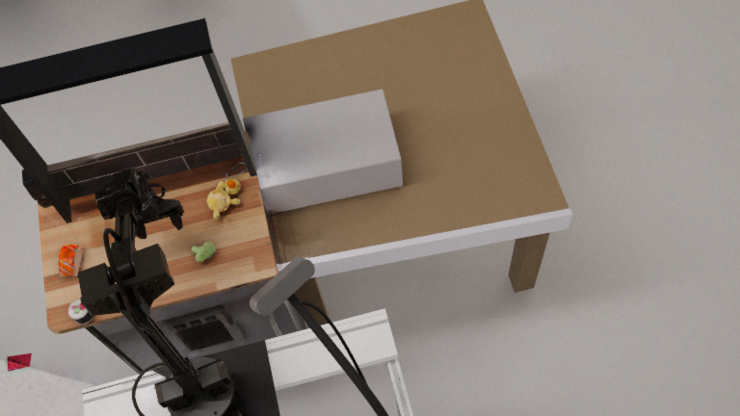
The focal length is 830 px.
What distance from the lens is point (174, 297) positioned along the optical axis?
139.5cm

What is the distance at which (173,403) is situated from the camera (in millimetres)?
1177

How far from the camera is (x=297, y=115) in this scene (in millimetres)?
1566

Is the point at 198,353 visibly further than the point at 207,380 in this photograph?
Yes

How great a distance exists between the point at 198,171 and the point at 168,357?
1.591 feet

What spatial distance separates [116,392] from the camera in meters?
1.311

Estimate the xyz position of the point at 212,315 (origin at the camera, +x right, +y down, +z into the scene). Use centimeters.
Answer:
(-28.6, 19.5, 150.1)

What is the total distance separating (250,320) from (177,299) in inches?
8.92

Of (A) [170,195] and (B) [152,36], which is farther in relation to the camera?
(A) [170,195]

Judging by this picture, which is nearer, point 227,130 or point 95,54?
point 95,54

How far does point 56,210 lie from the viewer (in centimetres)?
148.8

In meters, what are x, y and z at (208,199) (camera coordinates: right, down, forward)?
(-0.281, -0.014, 1.438)

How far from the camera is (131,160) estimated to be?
143.8 centimetres

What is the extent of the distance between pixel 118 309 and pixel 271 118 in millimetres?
646

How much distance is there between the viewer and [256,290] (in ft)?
4.843

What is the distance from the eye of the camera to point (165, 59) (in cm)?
117.9

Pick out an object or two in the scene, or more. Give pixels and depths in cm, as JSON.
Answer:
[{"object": "yellow plush duck", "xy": [222, 203], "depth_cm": 143.5}, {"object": "white box", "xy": [332, 149], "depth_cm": 152.6}, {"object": "orange salmon sushi", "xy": [66, 254], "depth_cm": 141.6}]

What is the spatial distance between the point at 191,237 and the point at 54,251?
24.2 cm
